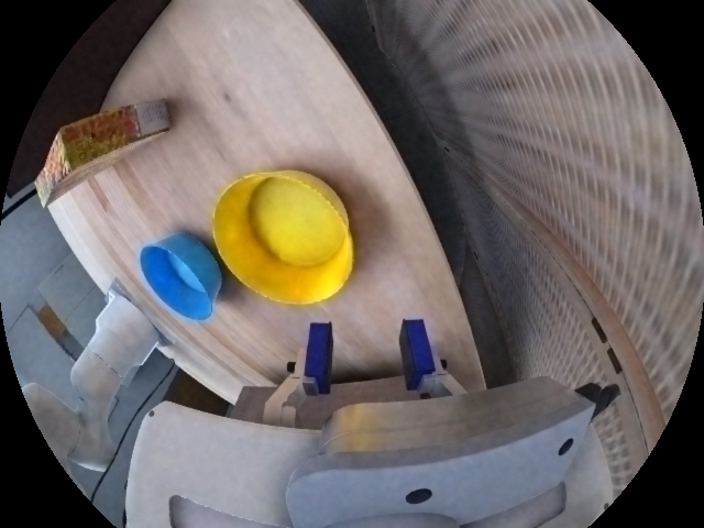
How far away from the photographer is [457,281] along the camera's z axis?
1.187 m

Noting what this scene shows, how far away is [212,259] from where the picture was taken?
249mm

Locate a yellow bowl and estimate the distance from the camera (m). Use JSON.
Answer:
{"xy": [275, 240], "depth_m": 0.224}

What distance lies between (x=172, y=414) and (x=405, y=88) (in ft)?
3.217

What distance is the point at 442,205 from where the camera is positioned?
0.962 metres

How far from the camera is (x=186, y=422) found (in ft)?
0.217

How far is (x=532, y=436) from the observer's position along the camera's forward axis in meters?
0.035

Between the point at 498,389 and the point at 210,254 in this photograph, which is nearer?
the point at 498,389

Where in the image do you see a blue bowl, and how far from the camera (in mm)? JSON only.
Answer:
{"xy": [186, 259], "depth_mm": 211}

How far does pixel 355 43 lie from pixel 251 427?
3.325 feet

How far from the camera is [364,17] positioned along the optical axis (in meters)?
0.547

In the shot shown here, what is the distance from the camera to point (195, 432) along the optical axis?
2.51 inches

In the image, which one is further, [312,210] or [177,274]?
[177,274]

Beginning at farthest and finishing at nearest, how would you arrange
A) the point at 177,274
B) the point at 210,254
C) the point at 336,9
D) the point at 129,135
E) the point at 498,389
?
1. the point at 336,9
2. the point at 177,274
3. the point at 210,254
4. the point at 129,135
5. the point at 498,389

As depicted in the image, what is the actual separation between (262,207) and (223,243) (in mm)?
47

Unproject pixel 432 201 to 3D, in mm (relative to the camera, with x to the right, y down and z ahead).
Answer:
(339, -260, 961)

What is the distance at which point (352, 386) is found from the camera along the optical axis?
0.284 metres

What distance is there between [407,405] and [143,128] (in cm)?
26.1

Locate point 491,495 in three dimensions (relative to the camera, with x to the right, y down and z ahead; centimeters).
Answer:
(3.6, 6.0, 3.5)
